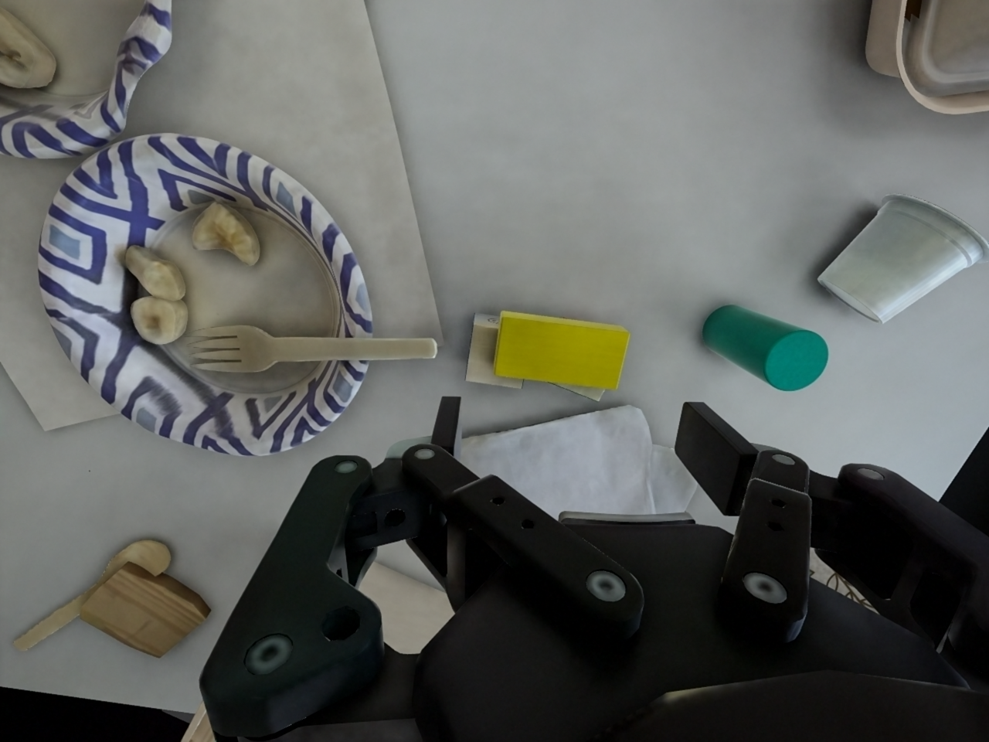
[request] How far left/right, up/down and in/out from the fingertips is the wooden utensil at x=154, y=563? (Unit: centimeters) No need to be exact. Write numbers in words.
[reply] twenty-five centimetres left, fifteen centimetres down, eight centimetres forward
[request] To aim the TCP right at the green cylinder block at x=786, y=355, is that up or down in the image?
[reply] up
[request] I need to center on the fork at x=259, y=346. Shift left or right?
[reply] left
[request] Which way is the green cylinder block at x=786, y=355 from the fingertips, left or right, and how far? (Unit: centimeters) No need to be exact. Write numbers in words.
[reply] ten centimetres right
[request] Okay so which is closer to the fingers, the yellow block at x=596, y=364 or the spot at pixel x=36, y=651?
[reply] the yellow block at x=596, y=364
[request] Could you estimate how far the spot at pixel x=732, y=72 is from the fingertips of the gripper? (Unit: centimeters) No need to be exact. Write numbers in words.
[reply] eighteen centimetres
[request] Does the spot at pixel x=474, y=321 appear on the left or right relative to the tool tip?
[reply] left
